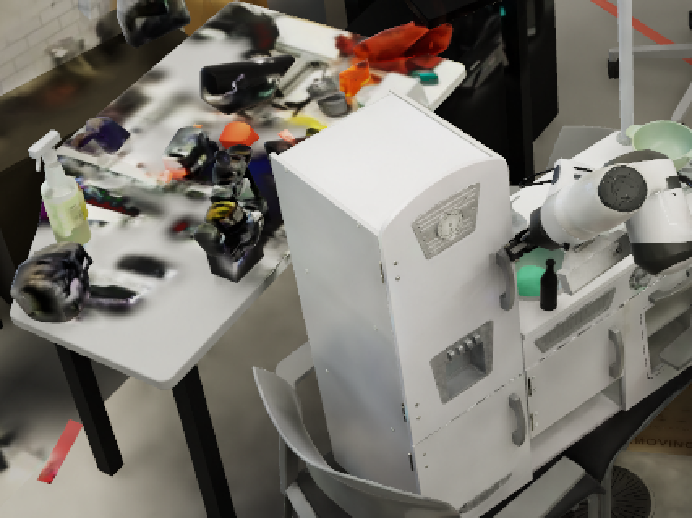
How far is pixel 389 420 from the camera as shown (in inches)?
101.42

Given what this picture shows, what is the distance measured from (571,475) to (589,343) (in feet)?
0.812

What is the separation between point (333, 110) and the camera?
354.0cm

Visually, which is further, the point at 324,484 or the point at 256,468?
the point at 256,468

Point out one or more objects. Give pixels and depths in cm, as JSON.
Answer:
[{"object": "black bottle", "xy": [545, 282], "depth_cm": 256.8}, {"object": "white cabinet", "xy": [459, 352], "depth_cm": 247.5}]

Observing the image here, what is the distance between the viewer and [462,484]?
2692 millimetres

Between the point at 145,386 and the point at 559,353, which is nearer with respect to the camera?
the point at 559,353

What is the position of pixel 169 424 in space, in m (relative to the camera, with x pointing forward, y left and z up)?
(3.717, 0.439, -0.413)

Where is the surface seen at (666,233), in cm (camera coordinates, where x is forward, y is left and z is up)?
(213.6, -46.0, 3.6)

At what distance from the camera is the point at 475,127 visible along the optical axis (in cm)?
403.4

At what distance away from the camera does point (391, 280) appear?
7.529 ft

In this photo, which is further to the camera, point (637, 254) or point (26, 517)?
point (26, 517)

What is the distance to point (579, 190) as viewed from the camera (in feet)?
6.977

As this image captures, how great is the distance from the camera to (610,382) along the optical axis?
2.833 m

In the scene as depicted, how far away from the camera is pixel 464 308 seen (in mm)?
2442

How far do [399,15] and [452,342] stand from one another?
5.679 feet

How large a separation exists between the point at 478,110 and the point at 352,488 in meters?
1.640

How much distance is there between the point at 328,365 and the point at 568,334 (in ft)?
1.422
